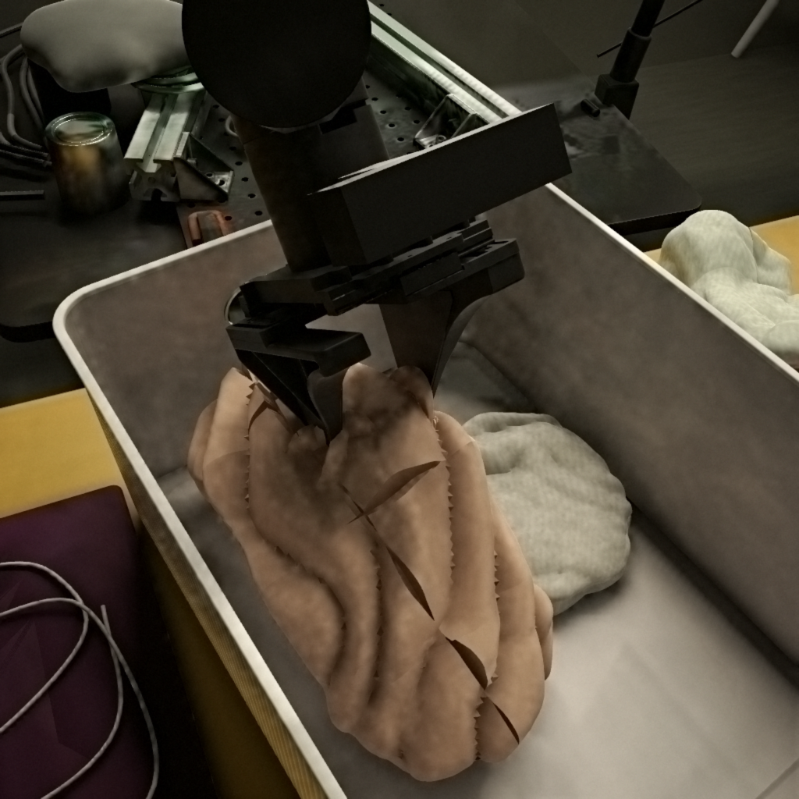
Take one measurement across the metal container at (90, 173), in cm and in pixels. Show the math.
Physical span ≈ 8.3 cm
Endpoints: (75, 112), (101, 213)
Span in pixels = √((101 − 75)² + (213 − 112)²) = 104 px
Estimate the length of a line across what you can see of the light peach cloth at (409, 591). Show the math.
Physical span ≈ 18.1 cm
Endpoints: (315, 426), (505, 758)
Span in pixels = √((505 − 315)² + (758 − 426)²) = 383 px
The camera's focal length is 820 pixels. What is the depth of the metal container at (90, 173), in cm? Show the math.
Distance = focal length × physical span ÷ span in pixels = 820 × 8.3 ÷ 104 = 65.4 cm
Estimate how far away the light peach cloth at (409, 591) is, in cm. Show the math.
Distance = focal length × physical span ÷ span in pixels = 820 × 18.1 ÷ 383 = 38.8 cm
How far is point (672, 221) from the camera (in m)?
0.735
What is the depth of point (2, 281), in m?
0.627
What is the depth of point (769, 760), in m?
0.432
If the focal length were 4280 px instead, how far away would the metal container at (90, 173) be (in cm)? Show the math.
Distance = focal length × physical span ÷ span in pixels = 4280 × 8.3 ÷ 104 = 341.6 cm
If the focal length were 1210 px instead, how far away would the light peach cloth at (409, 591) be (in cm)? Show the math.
Distance = focal length × physical span ÷ span in pixels = 1210 × 18.1 ÷ 383 = 57.2 cm
